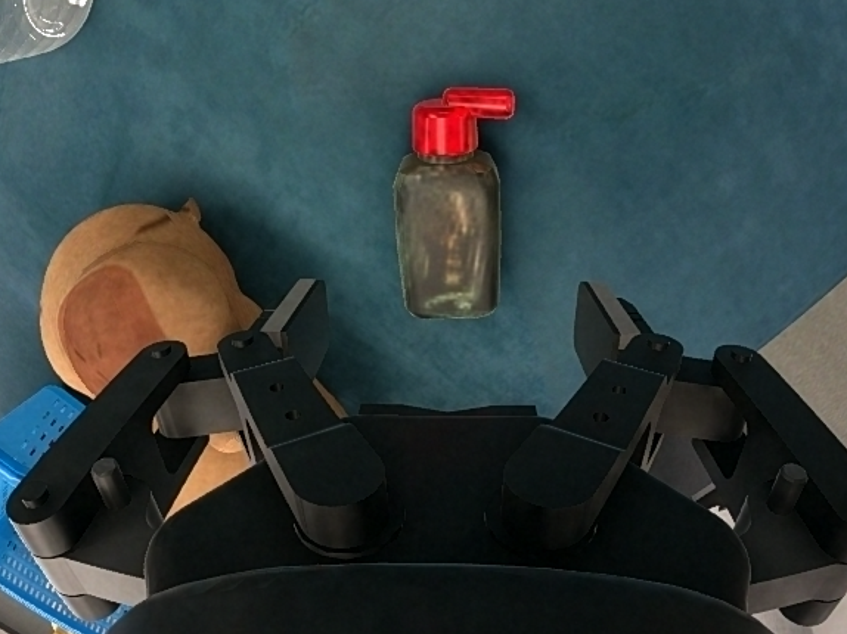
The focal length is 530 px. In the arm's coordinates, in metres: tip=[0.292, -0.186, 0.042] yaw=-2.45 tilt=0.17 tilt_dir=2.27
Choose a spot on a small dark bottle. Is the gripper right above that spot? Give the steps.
Small dark bottle: at (456, 179)
Going straight down, the gripper lands at: (453, 209)
Offset right in the picture ≈ 0.000 m
Offset up in the picture ≈ 0.013 m
Picture right, in the arm's axes = (cos(yaw), sin(yaw)) = (cos(-2.45), sin(-2.45)) = (-0.770, -0.638)
Picture up, in the arm's axes = (-sin(yaw), cos(yaw)) = (0.638, -0.770)
Move = offset right × picture right + offset up × picture up = 0.000 × (-0.770, -0.638) + 0.013 × (0.638, -0.770) = (0.008, -0.010) m
New position = tip + move = (0.292, -0.186) + (0.008, -0.010) = (0.300, -0.196) m
Distance to move = √(0.008² + (-0.010)²) = 0.013 m
Lined up (within 0.02 m)? 0.013 < 0.02, so yes
